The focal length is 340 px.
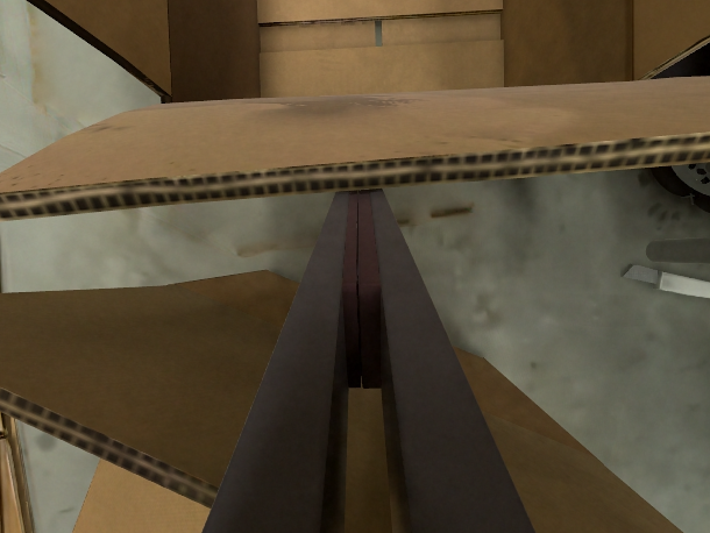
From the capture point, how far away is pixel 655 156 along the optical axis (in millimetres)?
82

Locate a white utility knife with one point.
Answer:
(655,277)

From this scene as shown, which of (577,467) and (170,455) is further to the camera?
(577,467)

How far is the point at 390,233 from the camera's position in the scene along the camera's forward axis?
0.200 feet

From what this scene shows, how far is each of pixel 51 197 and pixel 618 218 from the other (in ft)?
1.689

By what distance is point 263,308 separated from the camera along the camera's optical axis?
245mm

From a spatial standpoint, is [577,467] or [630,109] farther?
[577,467]

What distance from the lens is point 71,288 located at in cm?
43.8

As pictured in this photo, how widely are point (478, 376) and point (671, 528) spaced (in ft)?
0.517

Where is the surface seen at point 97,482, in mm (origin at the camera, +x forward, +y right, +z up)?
(218, -167, -140)

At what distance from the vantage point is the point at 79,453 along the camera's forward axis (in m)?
0.446

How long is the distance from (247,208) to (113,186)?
35.4 centimetres

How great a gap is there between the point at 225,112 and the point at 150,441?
0.122 m

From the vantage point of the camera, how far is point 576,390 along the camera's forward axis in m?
0.420

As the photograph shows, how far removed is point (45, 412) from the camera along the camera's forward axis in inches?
2.80

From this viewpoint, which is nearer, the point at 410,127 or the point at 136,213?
the point at 410,127

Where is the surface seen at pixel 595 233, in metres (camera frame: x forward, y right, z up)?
(0.412, 0.293, 0.041)

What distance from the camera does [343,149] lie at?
0.092 m
